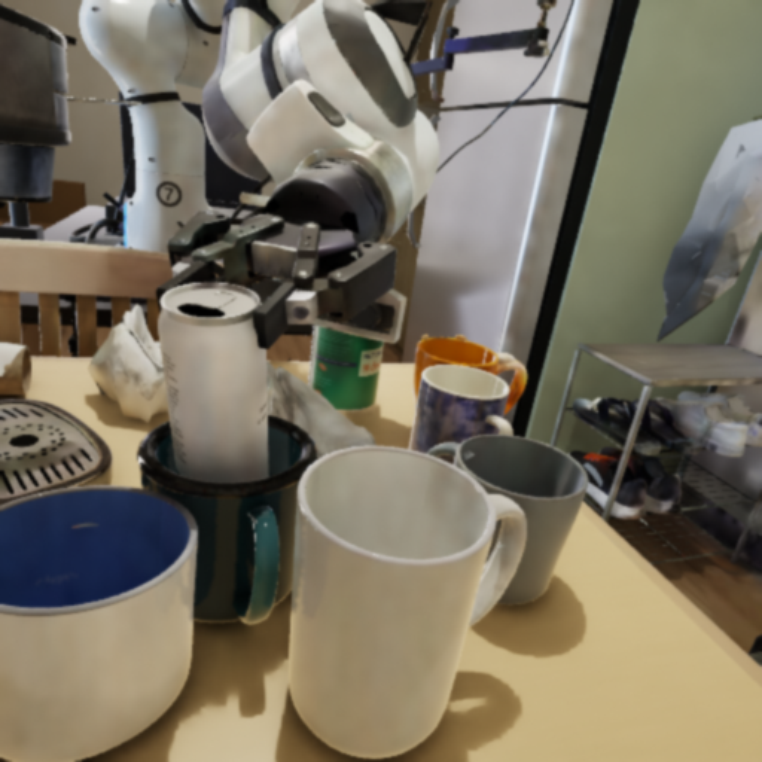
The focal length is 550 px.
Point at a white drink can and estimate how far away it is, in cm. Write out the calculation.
Location: (213, 356)
Endpoints: (165, 388), (266, 376)
Span in pixels = √((266 − 165)² + (388 − 376)²) = 102 px
True span ≈ 5.3 cm
Depth = focal length × true span / span in pixels = 550 × 5.3 / 102 = 28.6 cm
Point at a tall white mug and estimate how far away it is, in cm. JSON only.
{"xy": [353, 654], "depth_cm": 23.2}
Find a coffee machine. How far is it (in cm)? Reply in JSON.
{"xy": [69, 433], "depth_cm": 45.9}
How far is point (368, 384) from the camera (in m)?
0.612
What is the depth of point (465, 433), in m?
0.470
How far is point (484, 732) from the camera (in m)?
0.284
